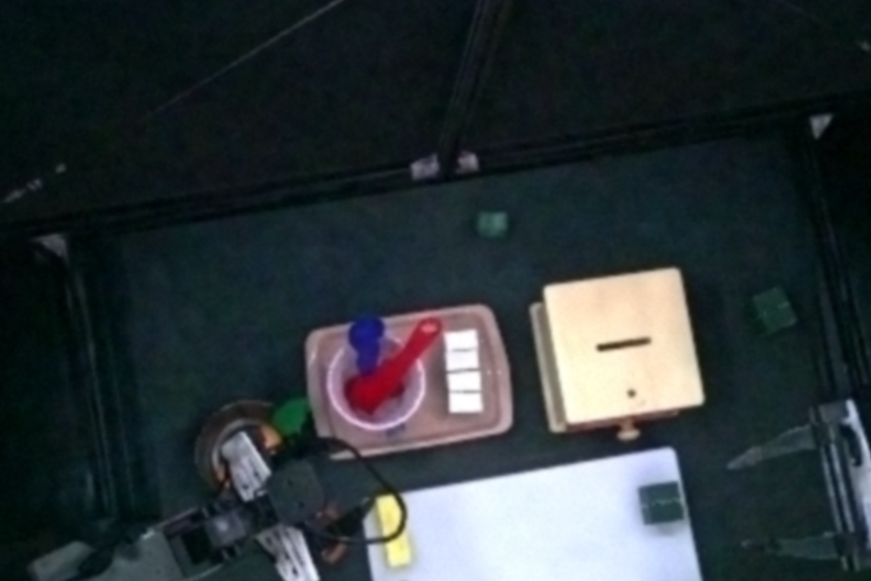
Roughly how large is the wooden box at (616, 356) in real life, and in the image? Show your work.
True span: about 17.7 cm
Edges: (603, 278), (631, 438)
Span in pixels = sqrt((631 - 603)^2 + (438 - 278)^2) = 162 px
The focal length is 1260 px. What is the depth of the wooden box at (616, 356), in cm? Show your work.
Distance = focal length * true span / span in pixels = 1260 * 17.7 / 162 = 137.7 cm
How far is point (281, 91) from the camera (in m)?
1.17
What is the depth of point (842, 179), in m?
1.50
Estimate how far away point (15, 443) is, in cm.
139.8
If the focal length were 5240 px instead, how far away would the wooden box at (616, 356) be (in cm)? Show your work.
Distance = focal length * true span / span in pixels = 5240 * 17.7 / 162 = 572.5 cm
